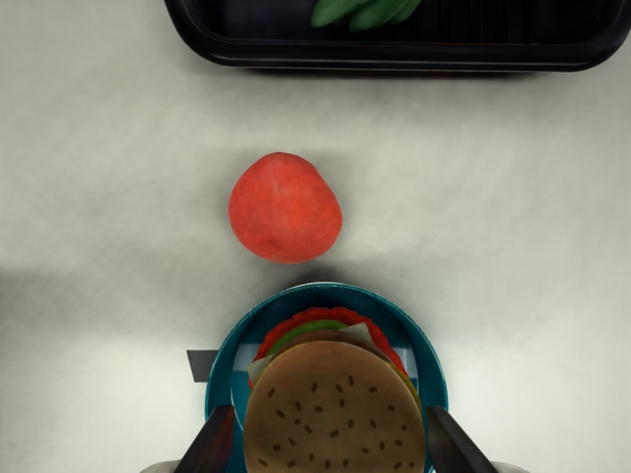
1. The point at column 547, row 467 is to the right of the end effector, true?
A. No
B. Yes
B
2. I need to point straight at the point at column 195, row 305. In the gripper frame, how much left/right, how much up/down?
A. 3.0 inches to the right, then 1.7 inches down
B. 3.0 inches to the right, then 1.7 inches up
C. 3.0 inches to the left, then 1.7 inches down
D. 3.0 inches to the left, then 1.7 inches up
D
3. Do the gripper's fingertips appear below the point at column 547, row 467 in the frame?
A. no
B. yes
A
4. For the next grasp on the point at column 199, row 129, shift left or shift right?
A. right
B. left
B
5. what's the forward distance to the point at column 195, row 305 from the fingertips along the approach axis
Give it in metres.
0.029 metres.
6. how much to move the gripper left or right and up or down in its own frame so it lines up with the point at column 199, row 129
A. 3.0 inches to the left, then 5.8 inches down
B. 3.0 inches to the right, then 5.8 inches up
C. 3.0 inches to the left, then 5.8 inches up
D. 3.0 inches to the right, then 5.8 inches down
C
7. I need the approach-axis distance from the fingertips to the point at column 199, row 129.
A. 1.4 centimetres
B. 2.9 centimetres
B
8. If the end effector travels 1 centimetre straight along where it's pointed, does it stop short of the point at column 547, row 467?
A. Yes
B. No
A
